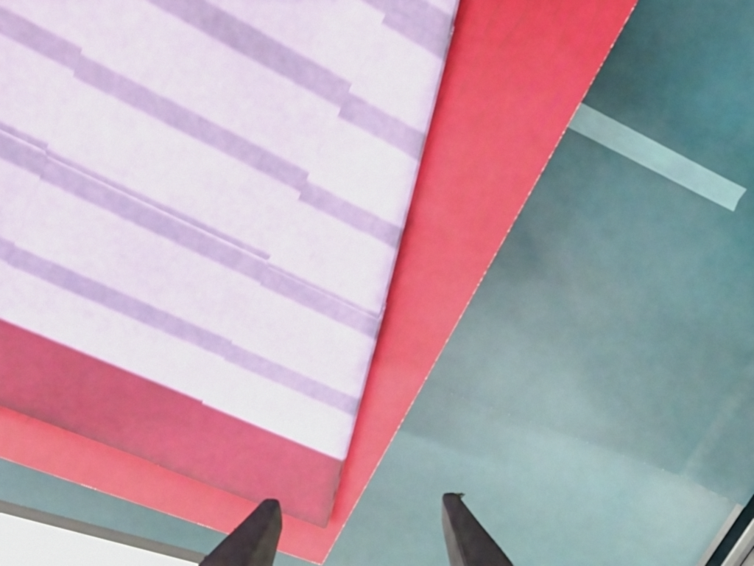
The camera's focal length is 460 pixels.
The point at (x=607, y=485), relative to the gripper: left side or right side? right
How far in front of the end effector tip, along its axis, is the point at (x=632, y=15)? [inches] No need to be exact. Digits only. 7
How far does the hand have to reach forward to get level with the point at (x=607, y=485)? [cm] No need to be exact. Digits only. 10
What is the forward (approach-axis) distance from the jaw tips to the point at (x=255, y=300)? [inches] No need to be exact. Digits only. 2
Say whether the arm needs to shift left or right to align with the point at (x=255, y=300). left
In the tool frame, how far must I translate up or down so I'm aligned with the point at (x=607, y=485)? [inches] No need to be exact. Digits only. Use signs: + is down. 6
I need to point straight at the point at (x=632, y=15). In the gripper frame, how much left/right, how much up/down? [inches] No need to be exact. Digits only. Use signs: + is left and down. (-5, -4)
